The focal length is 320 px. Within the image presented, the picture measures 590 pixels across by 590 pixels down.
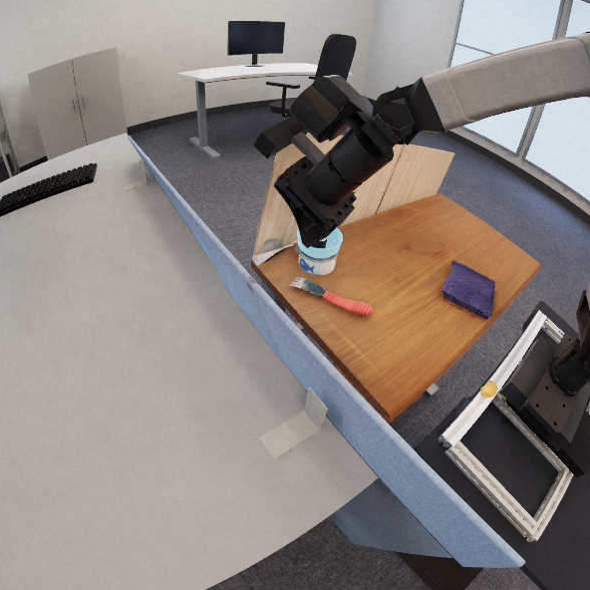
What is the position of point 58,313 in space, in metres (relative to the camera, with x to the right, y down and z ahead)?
(-0.388, 0.029, 0.423)

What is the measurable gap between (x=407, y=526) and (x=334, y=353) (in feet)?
0.881

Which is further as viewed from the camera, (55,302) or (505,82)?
(55,302)

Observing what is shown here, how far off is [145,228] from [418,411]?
3.582 ft

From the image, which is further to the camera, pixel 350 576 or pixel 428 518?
pixel 350 576

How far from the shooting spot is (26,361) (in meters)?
0.356

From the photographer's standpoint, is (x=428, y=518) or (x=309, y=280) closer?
(x=428, y=518)

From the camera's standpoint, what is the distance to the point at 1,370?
33.7cm

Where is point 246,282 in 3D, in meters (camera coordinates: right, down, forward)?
(-0.055, -0.014, 0.363)

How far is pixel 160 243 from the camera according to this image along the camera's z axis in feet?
1.805

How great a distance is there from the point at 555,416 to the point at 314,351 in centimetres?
34.9

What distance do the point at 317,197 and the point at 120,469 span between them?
0.400 metres

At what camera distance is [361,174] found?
332mm

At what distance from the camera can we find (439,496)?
8.22 inches

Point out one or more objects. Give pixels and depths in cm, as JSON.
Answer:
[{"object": "purple folded towel", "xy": [477, 301], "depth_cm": 49.9}, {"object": "red fork", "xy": [364, 308], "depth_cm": 47.0}]

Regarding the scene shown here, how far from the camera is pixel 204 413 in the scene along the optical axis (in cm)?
34.4

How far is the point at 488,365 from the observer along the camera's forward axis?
1.247m

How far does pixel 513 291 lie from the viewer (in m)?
0.547
